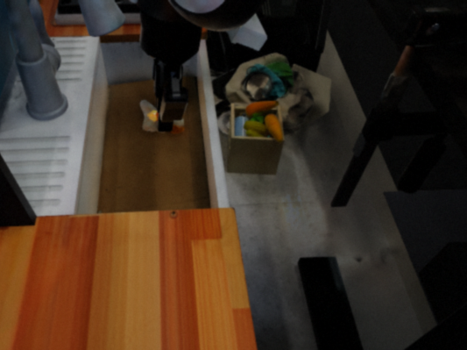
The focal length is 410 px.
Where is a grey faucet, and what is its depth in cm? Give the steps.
Location: (29, 41)
Endpoints: (13, 32), (34, 26)
Size in pixels = √((34 - 13)² + (32 - 26)²) = 22 px
Physical size ≈ 2.2 cm
Depth = focal length · physical size / size in pixels = 410 · 2.2 / 22 = 41.0 cm
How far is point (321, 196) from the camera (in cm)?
112.6
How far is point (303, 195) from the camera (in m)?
1.13
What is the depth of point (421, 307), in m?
0.93
